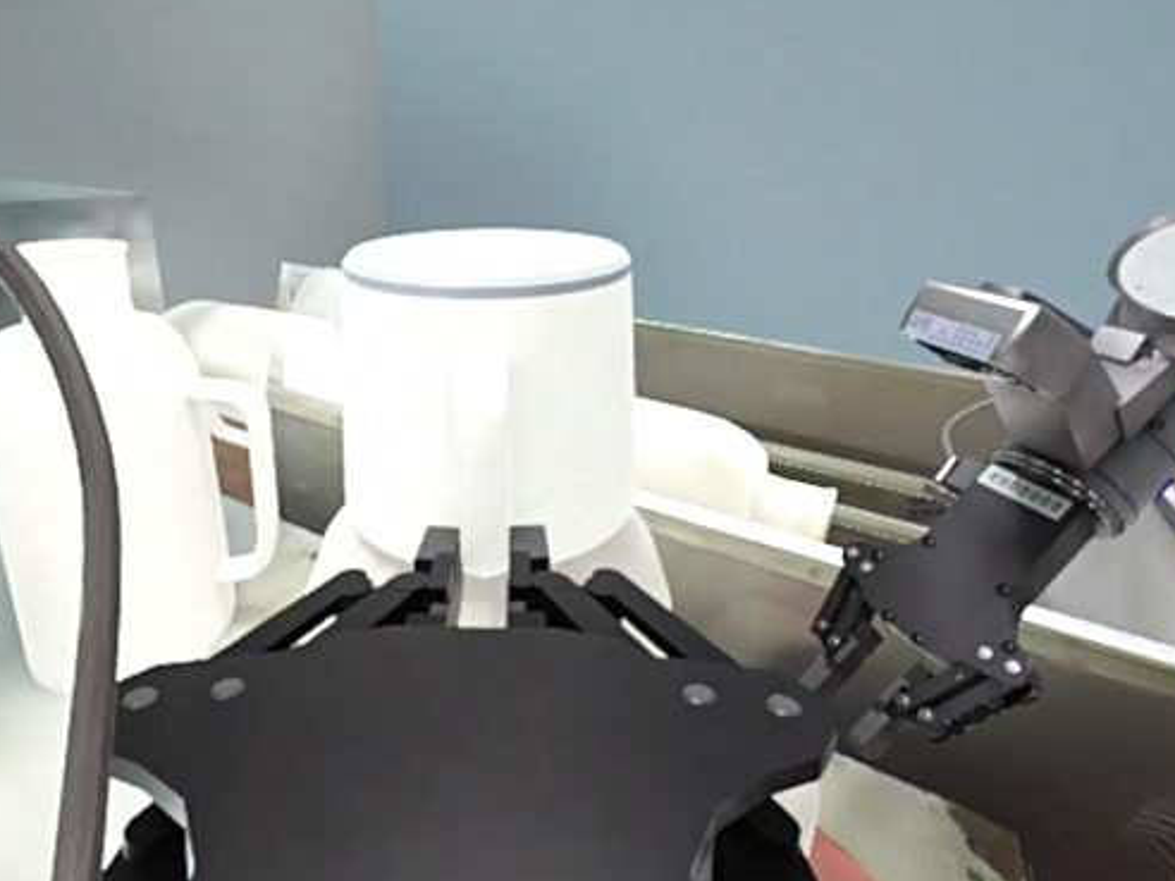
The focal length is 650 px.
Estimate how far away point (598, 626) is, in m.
0.10
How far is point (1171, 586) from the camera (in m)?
0.43
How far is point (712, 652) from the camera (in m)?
0.10
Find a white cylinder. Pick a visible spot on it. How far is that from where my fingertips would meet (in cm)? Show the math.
Where the fingertips would meet: pixel (486, 553), depth ≈ 15.2 cm
White cylinder: pixel (478, 335), depth ≈ 15.0 cm
Forward = object depth − fingertip depth = 15.0 − 15.2 = -0.2 cm
Right of the fingertips ≈ -0.2 cm
Down from the fingertips ≈ -5.0 cm
Total distance = √(forward² + right² + down²) = √((-0.2)² + (-0.2)² + (-5.0)²) = 5.0 cm
